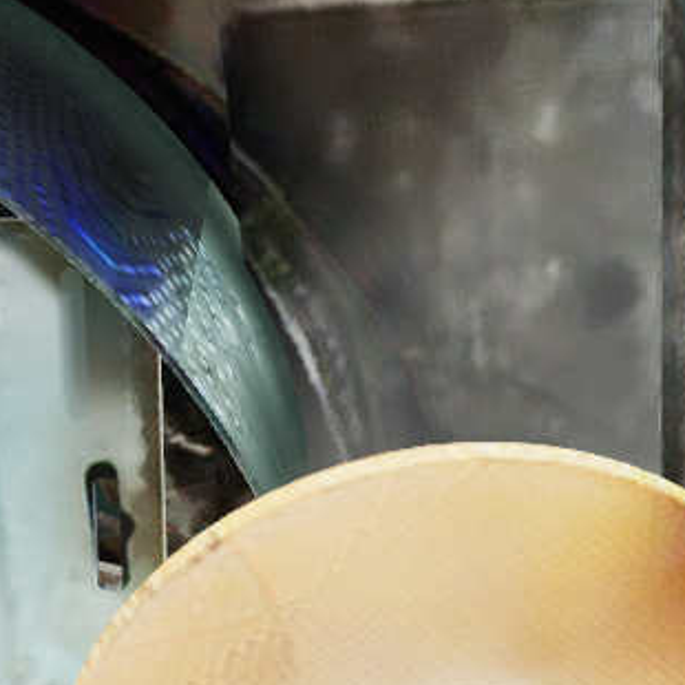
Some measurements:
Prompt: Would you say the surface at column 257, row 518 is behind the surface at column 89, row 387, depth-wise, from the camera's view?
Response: No

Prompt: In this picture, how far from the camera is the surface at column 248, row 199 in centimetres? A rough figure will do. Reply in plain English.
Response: 32 cm or so.

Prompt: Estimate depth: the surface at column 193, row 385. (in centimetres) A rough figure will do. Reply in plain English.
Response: The depth is 25 cm.

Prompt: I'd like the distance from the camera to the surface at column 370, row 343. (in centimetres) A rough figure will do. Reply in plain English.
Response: It's about 33 cm away.

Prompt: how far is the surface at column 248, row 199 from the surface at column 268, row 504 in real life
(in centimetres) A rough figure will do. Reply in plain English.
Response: Around 15 cm, point to point.

